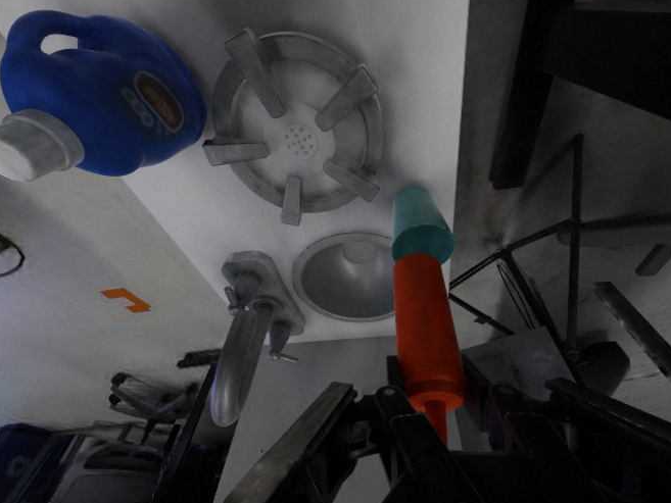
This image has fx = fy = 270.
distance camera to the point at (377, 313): 0.383 m.
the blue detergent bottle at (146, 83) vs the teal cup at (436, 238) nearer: The blue detergent bottle.
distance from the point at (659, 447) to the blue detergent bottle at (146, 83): 0.264 m.
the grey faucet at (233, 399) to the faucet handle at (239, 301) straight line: 0.105 m.
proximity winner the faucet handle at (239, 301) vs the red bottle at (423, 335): The red bottle.
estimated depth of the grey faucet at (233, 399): 0.214 m.
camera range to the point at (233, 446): 0.355 m.
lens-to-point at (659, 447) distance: 0.068 m.
